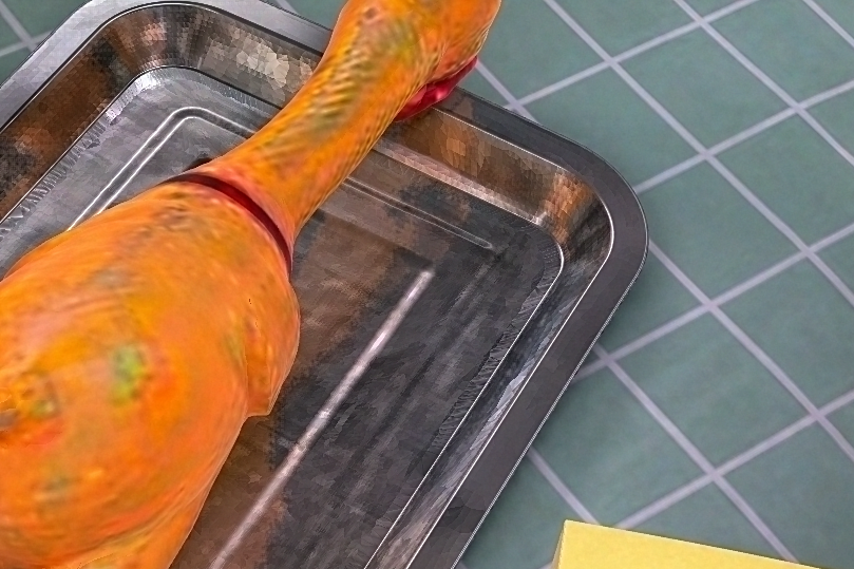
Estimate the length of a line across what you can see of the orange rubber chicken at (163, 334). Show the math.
Actual size ≈ 6.9 cm
Endpoints: (33, 250), (273, 405)
Size in pixels = √((273 - 33)² + (405 - 250)²) = 286 px
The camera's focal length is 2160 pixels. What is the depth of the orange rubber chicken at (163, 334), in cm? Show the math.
Distance from the camera = focal length × actual size / size in pixels = 2160 × 6.9 / 286 = 52.1 cm
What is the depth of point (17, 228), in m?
0.61
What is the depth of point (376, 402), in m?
0.59
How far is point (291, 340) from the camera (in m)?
0.54
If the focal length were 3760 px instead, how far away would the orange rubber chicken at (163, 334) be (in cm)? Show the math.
Distance from the camera = focal length × actual size / size in pixels = 3760 × 6.9 / 286 = 90.7 cm
